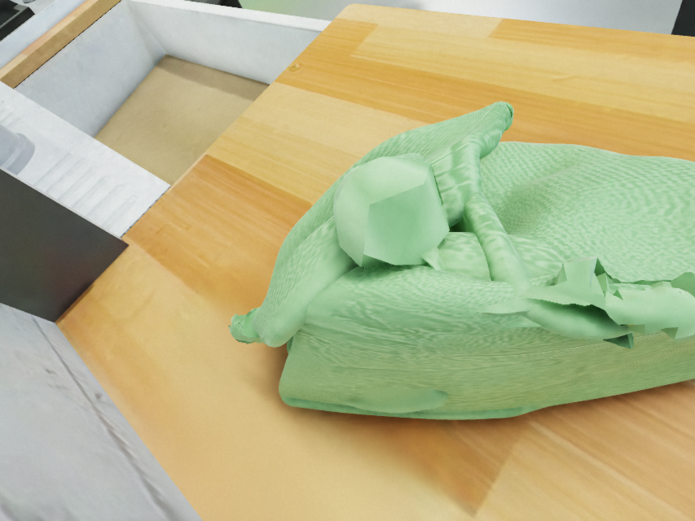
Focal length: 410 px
How far away from the viewer does the green towel seen at x=410, y=241 sit, in metres? No need to be exact. Reply in plain English.
It's about 0.06 m away.
For the log: distance between pixel x=220, y=261 and the green towel seen at x=410, y=241, in metres? No need to be exact. Reply in plain English.
Best guess: 0.13 m.
Estimate the real-world distance between pixel x=592, y=271 and pixel x=64, y=73. Answer in metres. No need to be exact. Reply in plain English.
Close to 0.54 m.
Pixel x=644, y=451 or pixel x=508, y=241: which one is nearer the camera? Reply in plain English.
That would be pixel x=508, y=241.
